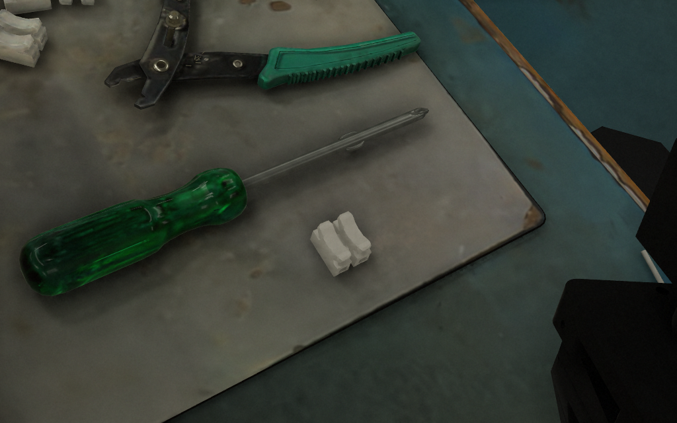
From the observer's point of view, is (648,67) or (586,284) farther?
(648,67)

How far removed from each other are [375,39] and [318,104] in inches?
2.03

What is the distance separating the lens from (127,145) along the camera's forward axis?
339mm

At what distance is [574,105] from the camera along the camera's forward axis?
1459 millimetres

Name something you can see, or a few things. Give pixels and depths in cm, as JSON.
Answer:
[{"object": "green handled screwdriver", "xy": [100, 234], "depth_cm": 29.6}, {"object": "connector", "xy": [336, 250], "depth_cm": 32.0}, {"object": "green handled wire cutters", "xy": [307, 64], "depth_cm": 36.5}]

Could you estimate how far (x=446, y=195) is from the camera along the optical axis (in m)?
0.358

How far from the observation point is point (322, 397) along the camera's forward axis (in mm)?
305

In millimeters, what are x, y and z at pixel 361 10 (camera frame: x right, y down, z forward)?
(11, -100, 401)

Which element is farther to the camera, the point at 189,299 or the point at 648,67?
the point at 648,67

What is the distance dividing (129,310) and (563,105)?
23.3 cm

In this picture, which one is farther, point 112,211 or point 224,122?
point 224,122

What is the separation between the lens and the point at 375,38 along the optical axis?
15.52 inches

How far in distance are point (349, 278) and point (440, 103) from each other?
10.5cm

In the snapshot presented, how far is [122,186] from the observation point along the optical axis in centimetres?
33.0

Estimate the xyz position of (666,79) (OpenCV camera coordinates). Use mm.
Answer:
(628, -252, 1536)

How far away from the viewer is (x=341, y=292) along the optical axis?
325 millimetres

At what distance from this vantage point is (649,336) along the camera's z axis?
0.215m

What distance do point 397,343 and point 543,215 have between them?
95 millimetres
